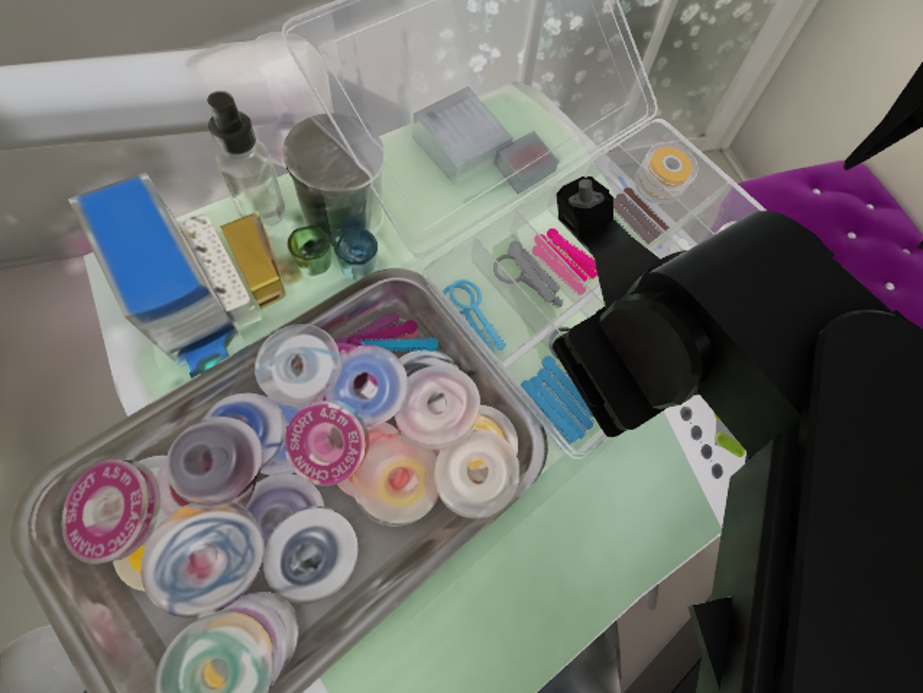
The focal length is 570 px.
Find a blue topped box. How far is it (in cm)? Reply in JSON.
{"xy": [148, 229], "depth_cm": 34.3}
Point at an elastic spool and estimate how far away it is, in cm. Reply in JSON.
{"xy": [402, 481], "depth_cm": 38.1}
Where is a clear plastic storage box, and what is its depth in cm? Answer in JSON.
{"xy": [511, 84], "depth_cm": 46.8}
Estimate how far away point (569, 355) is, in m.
0.334
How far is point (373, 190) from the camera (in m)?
0.407
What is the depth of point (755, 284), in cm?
21.7
